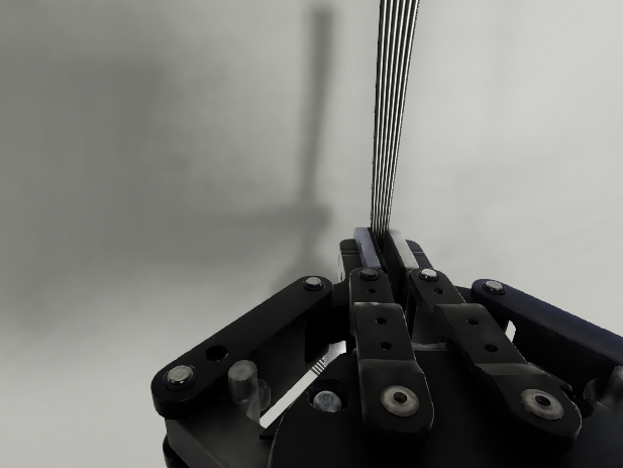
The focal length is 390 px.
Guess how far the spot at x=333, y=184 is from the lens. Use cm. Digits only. 19.9
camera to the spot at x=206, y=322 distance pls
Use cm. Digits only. 23.4
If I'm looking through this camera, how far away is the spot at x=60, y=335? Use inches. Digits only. 9.4
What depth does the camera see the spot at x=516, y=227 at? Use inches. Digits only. 8.2
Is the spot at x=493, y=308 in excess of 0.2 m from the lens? No.
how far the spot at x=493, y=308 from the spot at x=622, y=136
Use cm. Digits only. 14.1
